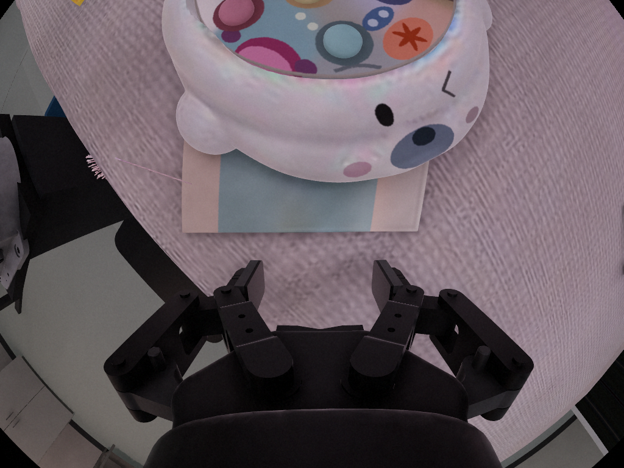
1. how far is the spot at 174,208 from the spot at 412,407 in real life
182 millimetres
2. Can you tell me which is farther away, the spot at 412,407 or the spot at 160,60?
The spot at 160,60
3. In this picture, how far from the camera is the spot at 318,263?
178 millimetres
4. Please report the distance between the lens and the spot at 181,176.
164 millimetres
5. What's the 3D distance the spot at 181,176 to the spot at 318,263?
114 millimetres
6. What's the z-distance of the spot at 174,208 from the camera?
170 millimetres
